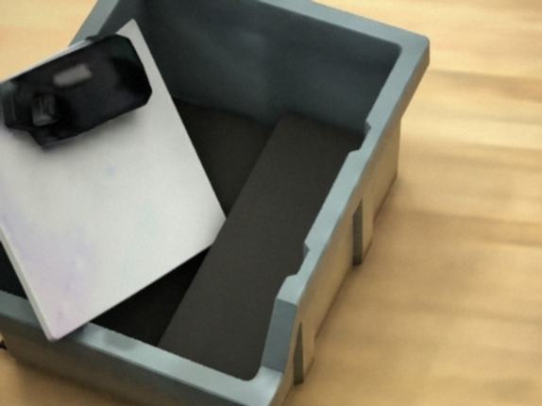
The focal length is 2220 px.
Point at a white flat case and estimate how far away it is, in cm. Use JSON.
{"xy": [76, 160], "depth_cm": 179.0}
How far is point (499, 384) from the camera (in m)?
1.83
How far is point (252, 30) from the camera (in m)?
1.89
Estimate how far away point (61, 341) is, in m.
1.74
